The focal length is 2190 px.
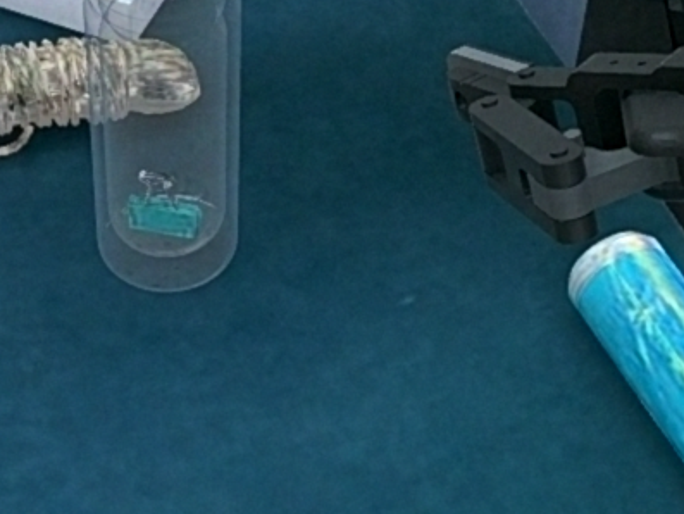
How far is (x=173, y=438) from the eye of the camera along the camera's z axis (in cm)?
96.6

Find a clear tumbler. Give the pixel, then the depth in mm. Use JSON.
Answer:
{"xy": [183, 187], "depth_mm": 963}

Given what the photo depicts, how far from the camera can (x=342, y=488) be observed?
0.95 m

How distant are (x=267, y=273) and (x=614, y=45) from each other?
1.161 ft

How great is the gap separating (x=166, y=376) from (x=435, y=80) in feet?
0.75

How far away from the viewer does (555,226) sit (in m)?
0.60

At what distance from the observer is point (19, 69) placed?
1.06 meters

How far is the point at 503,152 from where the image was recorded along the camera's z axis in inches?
24.20

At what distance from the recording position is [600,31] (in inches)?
27.87

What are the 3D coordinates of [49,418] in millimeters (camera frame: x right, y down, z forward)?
(-130, 72, 970)

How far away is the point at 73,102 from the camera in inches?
41.71

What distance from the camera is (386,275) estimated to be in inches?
40.65

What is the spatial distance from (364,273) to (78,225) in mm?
138

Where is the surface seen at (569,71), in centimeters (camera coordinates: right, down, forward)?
(6.4, -5.3, 63.9)
